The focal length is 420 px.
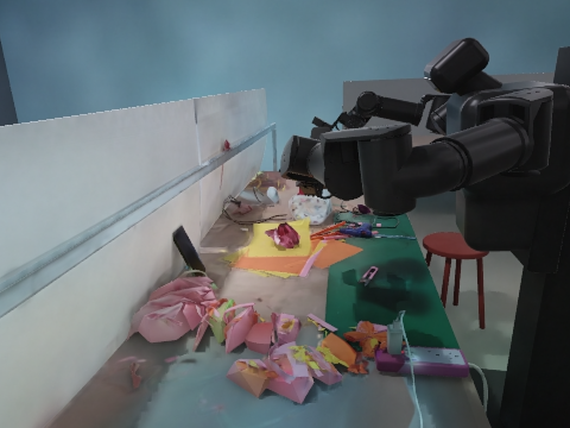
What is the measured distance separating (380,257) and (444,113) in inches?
18.15

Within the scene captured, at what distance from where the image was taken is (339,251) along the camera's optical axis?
1.388 m

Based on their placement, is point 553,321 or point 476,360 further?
point 476,360

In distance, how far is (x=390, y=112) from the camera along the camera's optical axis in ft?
5.023

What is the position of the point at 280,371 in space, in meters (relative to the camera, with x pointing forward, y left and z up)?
(0.757, 0.008, -0.282)

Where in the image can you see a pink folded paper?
(289, 326)

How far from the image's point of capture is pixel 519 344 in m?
1.153

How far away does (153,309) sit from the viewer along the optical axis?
960mm

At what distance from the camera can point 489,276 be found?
285.5cm

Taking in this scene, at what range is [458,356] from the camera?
0.824 meters

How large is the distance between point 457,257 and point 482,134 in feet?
5.181

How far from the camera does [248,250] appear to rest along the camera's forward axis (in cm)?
140.8

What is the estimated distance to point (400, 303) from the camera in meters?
1.068

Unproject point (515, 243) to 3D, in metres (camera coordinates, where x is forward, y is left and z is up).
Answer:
(0.977, -0.517, -0.065)

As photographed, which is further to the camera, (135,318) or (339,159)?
(135,318)

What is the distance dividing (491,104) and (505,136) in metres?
0.083

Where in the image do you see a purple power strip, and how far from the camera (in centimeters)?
[435,358], 81.7 centimeters

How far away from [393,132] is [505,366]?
1.829 m

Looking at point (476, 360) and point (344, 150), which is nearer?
point (344, 150)
